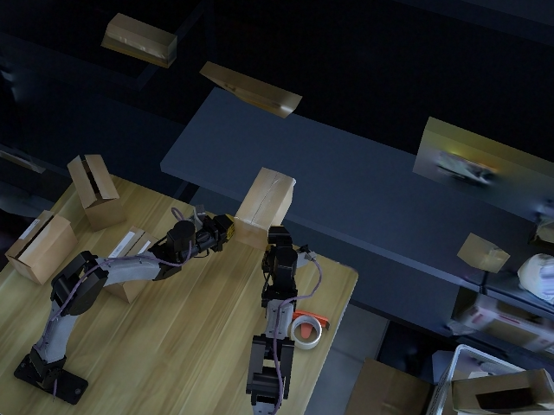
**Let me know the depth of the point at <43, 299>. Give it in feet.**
5.7

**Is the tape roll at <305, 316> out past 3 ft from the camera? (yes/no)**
yes

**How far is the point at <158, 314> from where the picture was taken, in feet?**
5.7

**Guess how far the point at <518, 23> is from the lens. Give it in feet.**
3.6

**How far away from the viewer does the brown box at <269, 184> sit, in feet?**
5.5

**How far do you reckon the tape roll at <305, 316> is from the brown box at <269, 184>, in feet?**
1.3

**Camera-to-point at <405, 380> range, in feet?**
6.8

